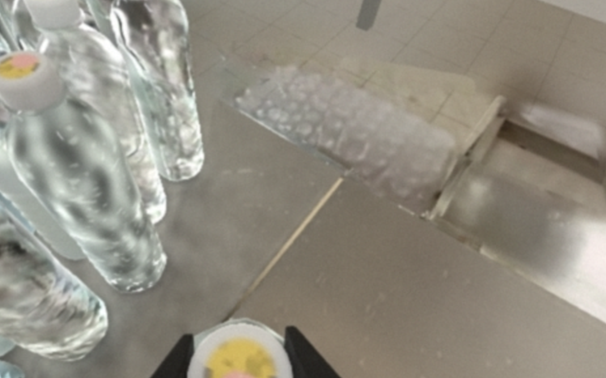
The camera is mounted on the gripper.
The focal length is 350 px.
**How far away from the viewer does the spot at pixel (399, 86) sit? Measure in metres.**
1.554

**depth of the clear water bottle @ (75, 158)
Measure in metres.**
0.176

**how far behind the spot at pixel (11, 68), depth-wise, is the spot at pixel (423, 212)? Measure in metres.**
1.037

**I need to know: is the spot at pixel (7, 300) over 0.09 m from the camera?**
Yes

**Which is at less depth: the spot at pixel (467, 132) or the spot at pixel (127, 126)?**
spot at pixel (127, 126)

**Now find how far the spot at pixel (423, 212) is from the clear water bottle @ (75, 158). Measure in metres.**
1.129

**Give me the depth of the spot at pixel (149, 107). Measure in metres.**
0.318

